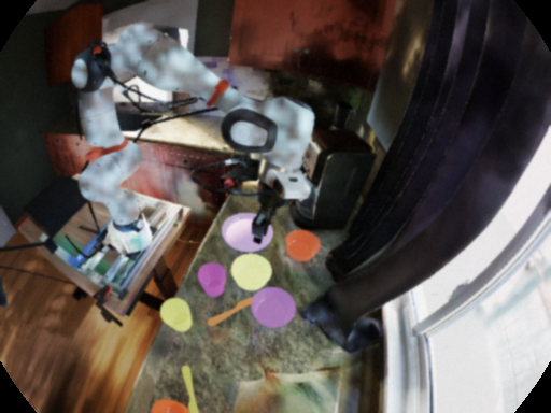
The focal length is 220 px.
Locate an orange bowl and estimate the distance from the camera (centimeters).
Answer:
(305, 244), 78.1 centimeters

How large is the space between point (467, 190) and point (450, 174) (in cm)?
8.9

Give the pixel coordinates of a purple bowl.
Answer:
[269,299]

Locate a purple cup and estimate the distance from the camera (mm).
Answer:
[215, 274], 599 mm

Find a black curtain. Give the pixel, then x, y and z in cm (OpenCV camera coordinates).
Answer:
(414, 225), at (30.0, 4.1, 40.2)

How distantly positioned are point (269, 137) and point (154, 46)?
29.5 centimetres

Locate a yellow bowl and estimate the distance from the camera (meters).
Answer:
(253, 271), 0.664 meters

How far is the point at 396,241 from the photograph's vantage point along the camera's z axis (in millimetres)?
438

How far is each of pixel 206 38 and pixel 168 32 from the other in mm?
394

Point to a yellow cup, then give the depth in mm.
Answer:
(172, 314), 490 mm

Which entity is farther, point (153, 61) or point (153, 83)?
point (153, 83)

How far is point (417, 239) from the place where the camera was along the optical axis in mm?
364

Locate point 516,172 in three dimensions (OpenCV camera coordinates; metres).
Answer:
(0.335, -0.047, 0.165)

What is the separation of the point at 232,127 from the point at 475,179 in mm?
423

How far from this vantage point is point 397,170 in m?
0.595

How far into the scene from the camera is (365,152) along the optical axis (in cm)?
65.8

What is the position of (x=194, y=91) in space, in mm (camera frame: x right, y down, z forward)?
(-185, -261, 424)

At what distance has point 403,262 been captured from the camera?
14.95 inches

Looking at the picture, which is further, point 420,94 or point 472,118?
point 420,94

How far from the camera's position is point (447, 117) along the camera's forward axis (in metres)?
0.324

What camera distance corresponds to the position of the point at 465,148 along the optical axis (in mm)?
287

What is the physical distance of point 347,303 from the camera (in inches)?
20.18
